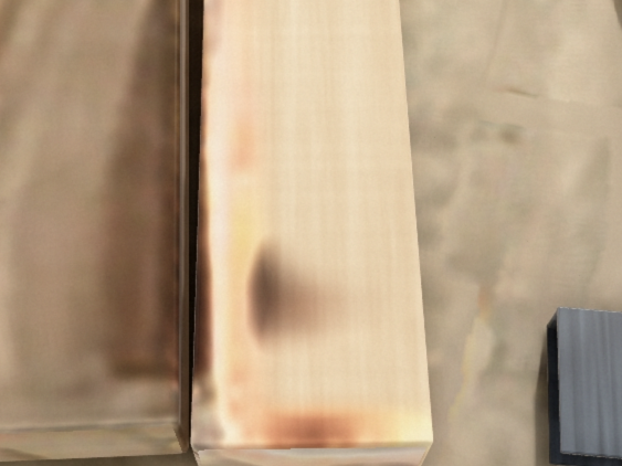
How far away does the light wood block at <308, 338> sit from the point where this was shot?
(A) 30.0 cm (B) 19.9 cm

B

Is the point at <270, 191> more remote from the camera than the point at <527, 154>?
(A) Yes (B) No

B

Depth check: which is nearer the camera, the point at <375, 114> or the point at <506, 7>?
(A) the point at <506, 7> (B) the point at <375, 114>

B

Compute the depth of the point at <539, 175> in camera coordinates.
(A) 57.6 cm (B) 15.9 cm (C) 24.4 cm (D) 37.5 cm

C

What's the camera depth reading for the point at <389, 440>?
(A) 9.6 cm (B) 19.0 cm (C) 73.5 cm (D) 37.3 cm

B

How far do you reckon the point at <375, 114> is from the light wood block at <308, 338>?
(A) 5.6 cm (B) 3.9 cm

A

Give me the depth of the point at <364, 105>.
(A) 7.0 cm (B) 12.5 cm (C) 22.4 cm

C

